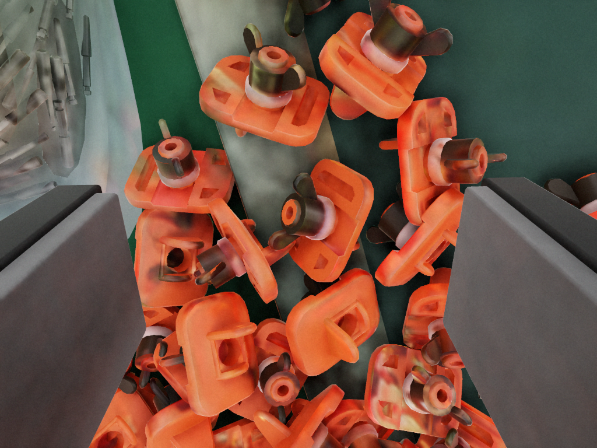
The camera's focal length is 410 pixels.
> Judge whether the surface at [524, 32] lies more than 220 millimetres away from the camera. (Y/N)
N
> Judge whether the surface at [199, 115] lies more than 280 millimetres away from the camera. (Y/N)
N
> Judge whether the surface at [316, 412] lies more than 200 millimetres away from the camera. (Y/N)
N
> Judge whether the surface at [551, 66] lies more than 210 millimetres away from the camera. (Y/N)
N
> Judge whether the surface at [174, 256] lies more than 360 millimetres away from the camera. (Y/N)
N
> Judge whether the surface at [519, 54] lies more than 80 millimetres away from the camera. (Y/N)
Y
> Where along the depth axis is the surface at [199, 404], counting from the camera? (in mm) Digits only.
122
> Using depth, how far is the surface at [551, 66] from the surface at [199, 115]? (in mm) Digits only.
116
